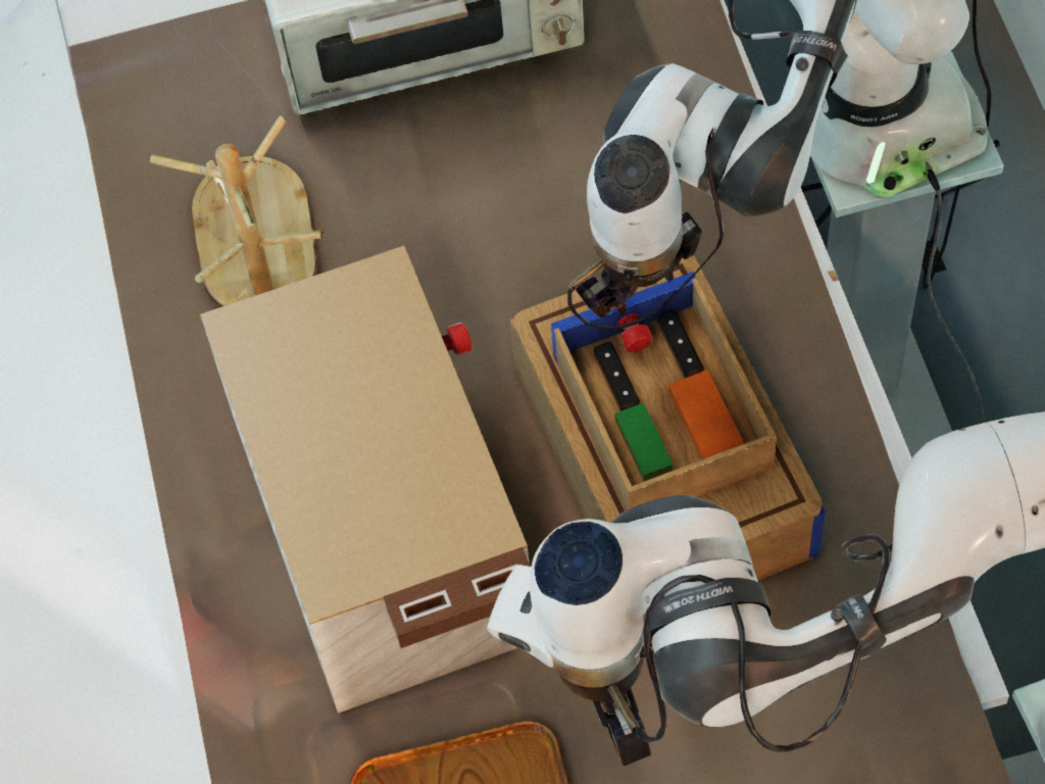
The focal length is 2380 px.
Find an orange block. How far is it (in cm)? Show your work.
Position in the image: (692, 391)
Edge pixels: (684, 424), (724, 405)
Apparent span = sqrt((724 - 684)^2 + (424 - 405)^2) = 44 px
Real span: about 4.6 cm
Depth = focal length * real span / apparent span = 2380 * 4.6 / 44 = 248.8 cm
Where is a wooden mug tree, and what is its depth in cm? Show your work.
Position in the image: (261, 242)
Edge pixels: (193, 228), (305, 191)
Apparent span = sqrt((305 - 193)^2 + (228 - 191)^2) = 118 px
Real span: about 13.9 cm
Depth = focal length * real span / apparent span = 2380 * 13.9 / 118 = 280.4 cm
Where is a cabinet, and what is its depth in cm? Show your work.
Position in the image: (406, 579)
Edge pixels: (317, 274), (451, 671)
Apparent span = sqrt((451 - 317)^2 + (671 - 274)^2) = 419 px
Real span: about 44.0 cm
Depth = focal length * real span / apparent span = 2380 * 44.0 / 419 = 249.9 cm
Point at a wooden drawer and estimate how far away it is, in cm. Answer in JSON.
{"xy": [586, 497], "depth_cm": 256.1}
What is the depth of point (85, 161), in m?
2.879
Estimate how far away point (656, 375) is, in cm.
254.3
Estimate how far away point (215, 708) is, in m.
2.527
